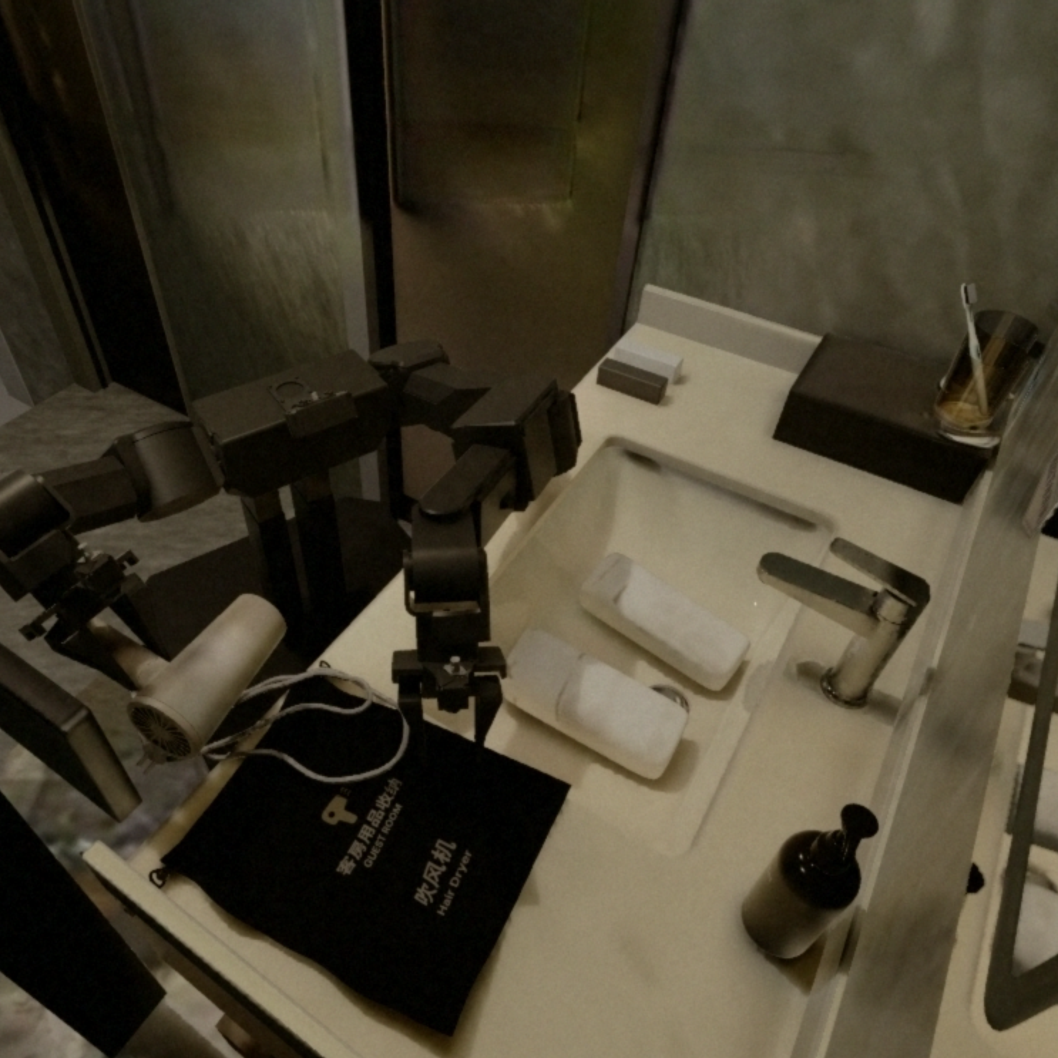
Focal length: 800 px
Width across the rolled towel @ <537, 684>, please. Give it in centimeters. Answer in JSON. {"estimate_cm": 9.6}
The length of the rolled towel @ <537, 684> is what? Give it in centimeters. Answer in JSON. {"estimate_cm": 21.6}
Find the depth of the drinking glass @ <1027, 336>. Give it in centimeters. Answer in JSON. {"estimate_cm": 103.0}
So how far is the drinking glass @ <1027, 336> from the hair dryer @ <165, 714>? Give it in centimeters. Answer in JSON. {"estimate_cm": 111.8}
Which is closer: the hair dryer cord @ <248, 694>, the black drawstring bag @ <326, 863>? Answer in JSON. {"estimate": "black drawstring bag"}
